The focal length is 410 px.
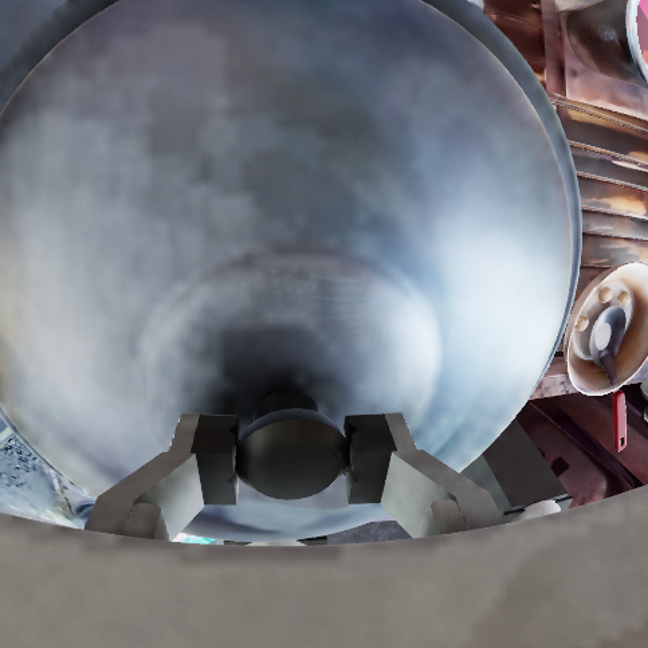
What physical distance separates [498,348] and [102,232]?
0.12 metres

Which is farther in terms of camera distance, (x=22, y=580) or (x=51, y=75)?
(x=51, y=75)

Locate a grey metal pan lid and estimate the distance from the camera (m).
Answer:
(268, 256), 0.094 m

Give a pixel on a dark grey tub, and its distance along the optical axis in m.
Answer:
[589, 30], 0.271 m

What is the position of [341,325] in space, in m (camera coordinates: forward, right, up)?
(0.103, 0.004, 0.000)

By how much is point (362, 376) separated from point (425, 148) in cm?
6.2

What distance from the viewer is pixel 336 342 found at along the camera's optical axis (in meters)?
0.10

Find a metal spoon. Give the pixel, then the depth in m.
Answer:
(611, 315), 0.479 m

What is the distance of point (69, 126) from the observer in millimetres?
80

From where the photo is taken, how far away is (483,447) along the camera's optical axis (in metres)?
0.17

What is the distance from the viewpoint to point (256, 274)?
9.3 centimetres

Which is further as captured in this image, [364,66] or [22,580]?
[364,66]

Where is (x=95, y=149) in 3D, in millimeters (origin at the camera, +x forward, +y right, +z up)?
(81, -53, 42)

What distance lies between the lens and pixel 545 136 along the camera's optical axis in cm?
11.6

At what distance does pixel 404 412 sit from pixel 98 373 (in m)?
0.09

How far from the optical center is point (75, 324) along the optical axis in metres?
0.10

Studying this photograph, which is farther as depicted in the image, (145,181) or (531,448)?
(531,448)

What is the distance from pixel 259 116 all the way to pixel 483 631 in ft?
0.34

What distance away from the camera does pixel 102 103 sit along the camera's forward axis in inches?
3.10

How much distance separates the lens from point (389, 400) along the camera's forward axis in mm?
119
